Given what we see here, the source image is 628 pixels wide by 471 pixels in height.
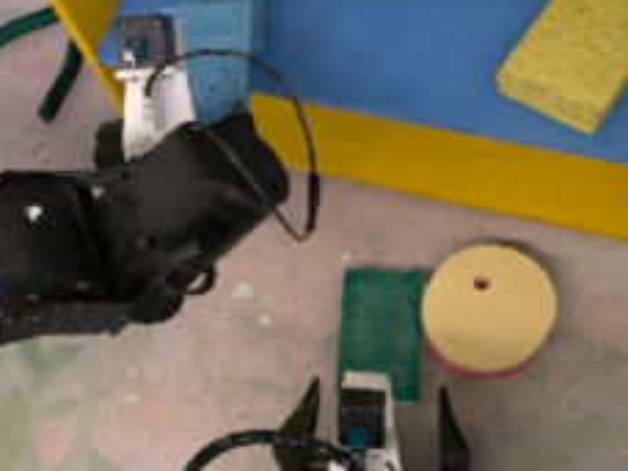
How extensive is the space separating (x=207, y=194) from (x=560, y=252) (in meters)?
0.440

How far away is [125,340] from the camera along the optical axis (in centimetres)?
79.6

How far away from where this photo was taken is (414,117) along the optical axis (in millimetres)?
687

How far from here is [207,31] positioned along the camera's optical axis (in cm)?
66.1

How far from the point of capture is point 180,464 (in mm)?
746

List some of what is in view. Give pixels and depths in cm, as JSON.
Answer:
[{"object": "yellow cleaning sponge", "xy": [588, 72], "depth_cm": 64.9}, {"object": "pale yellow disc", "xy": [510, 293], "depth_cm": 73.8}]

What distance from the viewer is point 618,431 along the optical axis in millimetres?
722

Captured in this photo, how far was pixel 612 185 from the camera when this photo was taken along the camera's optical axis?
78.8 centimetres

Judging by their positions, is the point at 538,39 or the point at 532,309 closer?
the point at 538,39

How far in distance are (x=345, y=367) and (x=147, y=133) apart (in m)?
0.311

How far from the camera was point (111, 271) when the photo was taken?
1.490 feet

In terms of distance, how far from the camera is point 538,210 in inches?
30.98

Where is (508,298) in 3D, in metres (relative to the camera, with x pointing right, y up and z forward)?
(0.153, -0.052, 0.736)

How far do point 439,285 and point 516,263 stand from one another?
64 millimetres

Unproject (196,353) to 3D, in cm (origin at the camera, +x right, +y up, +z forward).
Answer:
(-10.9, -10.9, 78.3)

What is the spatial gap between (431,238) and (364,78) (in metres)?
0.172
